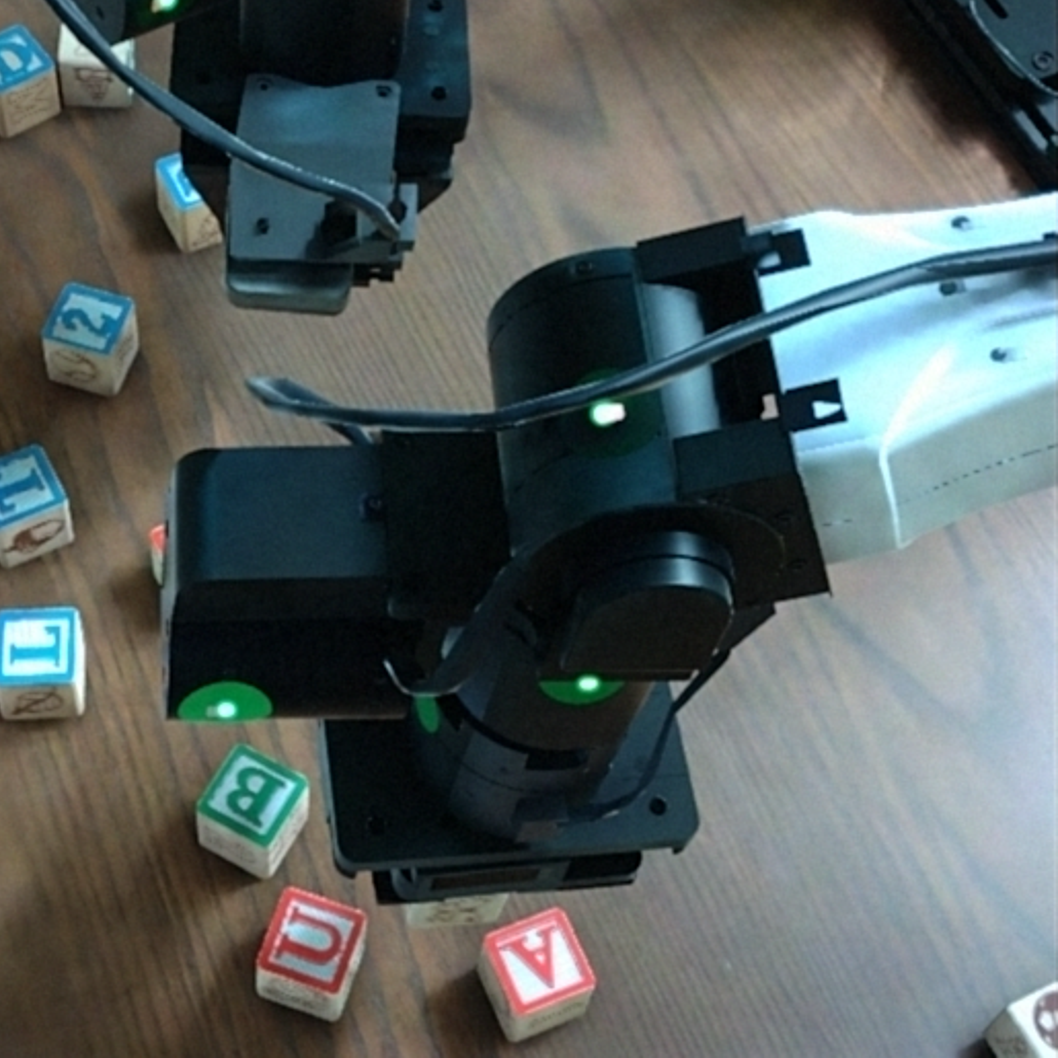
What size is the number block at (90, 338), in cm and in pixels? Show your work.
True size ~ 4.2 cm
Edge pixels: (77, 388), (103, 291)
Size in the image = sqrt((103 - 77)**2 + (388 - 291)**2) = 100 px
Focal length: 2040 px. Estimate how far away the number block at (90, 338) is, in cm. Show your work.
Depth = focal length * true size / size in the image = 2040 * 4.2 / 100 = 85.7 cm
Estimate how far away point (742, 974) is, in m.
0.722
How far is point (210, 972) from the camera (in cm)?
71.4
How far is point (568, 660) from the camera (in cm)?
43.3
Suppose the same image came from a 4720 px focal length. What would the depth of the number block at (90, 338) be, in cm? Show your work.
Depth = focal length * true size / size in the image = 4720 * 4.2 / 100 = 198.2 cm
